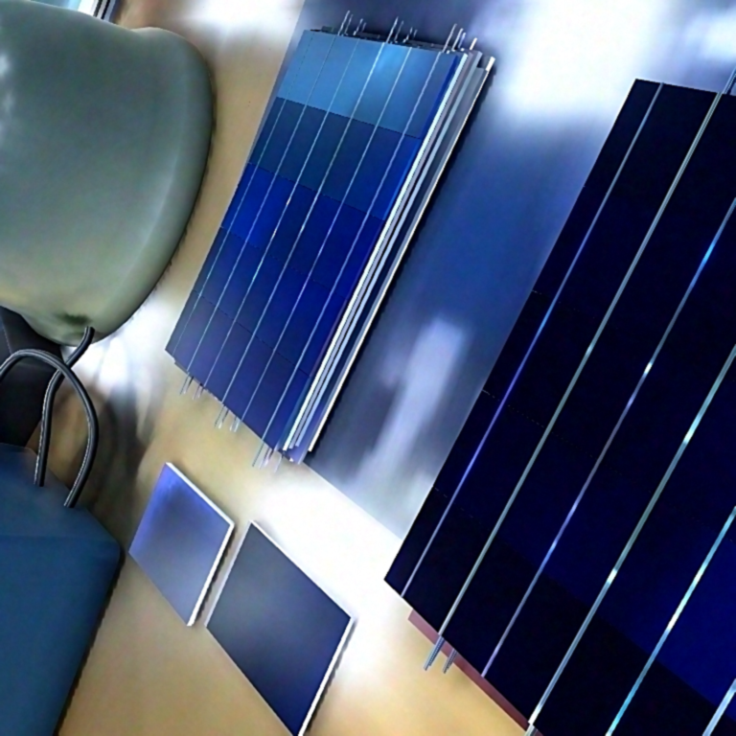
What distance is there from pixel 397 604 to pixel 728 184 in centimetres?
16.6

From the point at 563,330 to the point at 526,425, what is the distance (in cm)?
2.8

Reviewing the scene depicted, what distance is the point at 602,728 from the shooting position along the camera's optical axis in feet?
0.666

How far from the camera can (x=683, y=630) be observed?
0.642ft

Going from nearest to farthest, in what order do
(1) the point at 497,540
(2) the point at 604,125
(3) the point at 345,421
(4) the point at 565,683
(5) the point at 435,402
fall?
(4) the point at 565,683 < (1) the point at 497,540 < (2) the point at 604,125 < (5) the point at 435,402 < (3) the point at 345,421

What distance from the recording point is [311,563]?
12.96 inches

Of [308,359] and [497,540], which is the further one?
[308,359]

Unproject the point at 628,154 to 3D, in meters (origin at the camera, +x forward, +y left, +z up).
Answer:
(0.238, -0.070, 0.057)

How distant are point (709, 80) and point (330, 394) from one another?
165 mm

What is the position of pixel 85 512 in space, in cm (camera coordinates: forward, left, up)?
(45.3, 14.5, -7.4)

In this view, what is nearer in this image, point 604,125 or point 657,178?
point 657,178

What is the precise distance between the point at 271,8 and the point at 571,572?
0.349 meters

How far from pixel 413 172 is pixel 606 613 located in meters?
0.176

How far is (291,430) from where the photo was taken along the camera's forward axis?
0.334 meters

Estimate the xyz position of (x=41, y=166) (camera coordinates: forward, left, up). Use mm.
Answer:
(420, 155, 96)

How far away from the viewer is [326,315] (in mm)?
334

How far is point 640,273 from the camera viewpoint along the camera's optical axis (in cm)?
22.7

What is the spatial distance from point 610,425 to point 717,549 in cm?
4.1

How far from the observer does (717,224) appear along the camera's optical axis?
214 mm

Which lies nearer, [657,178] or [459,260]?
[657,178]

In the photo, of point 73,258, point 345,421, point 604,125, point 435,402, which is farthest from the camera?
point 73,258

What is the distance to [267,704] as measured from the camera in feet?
1.074

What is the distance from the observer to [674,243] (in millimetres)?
222
